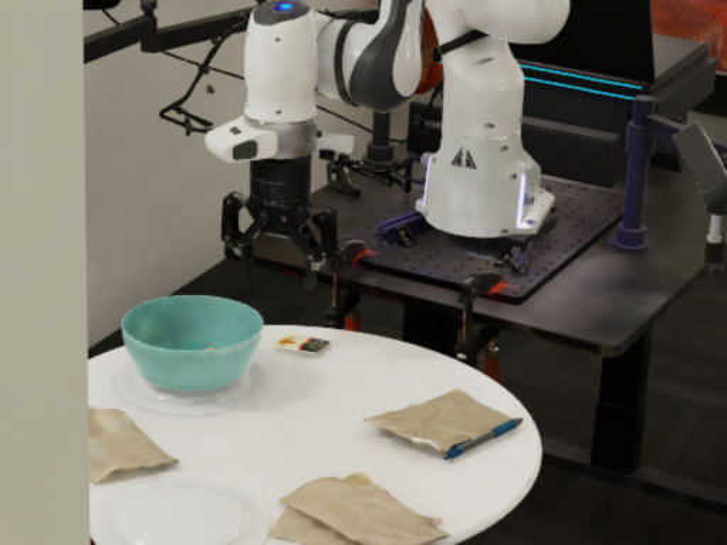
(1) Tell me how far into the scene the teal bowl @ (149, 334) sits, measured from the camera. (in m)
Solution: Approximately 2.41 m
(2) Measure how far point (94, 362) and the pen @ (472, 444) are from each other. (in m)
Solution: Approximately 0.50 m
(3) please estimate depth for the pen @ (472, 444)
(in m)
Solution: Approximately 2.23 m
